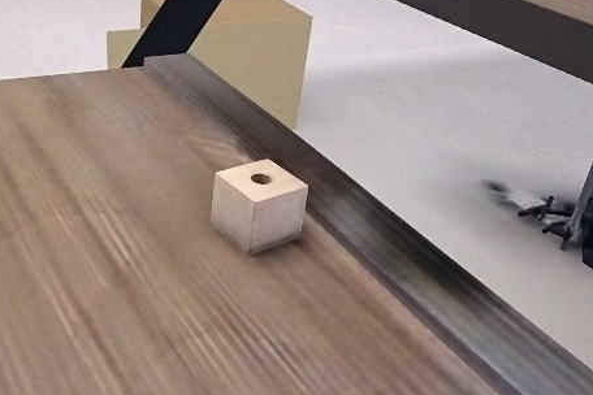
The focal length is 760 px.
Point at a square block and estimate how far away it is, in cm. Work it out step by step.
Position in the image: (262, 218)
Edge pixels: (212, 201), (304, 211)
Apparent span = √((304 − 212)² + (211 − 201)²) = 93 px
Real span ≈ 4.1 cm
Depth = focal length × real span ÷ apparent span = 760 × 4.1 ÷ 93 = 33.5 cm
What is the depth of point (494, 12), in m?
0.218
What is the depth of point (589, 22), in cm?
19.3
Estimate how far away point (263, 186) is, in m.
0.328
